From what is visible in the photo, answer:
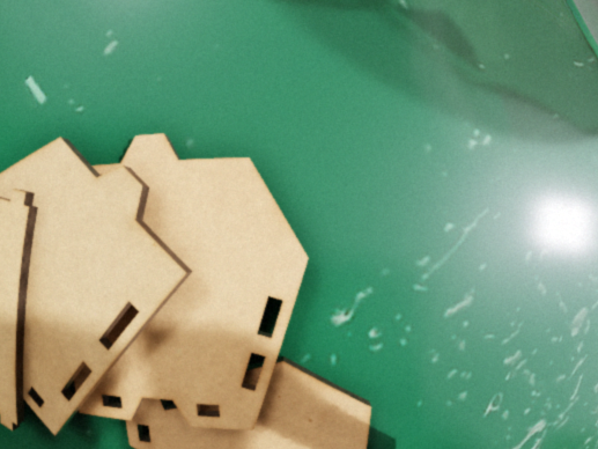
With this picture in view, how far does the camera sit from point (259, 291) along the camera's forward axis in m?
0.073

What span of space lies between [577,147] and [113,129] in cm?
11.0

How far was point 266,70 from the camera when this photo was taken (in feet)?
0.252

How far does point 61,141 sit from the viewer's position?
0.070 meters

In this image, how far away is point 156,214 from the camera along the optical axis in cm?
7.3

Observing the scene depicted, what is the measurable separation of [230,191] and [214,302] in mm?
22

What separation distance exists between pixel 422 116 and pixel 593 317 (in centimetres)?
7.1

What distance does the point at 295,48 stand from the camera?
0.252 ft

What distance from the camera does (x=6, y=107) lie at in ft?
0.244

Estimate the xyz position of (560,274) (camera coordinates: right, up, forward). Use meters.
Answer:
(0.065, -0.012, 0.081)

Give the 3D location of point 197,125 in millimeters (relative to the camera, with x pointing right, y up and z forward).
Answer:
(-21, 20, 77)

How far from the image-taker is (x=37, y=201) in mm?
70

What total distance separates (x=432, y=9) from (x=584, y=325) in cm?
8.8

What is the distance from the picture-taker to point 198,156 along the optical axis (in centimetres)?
7.7
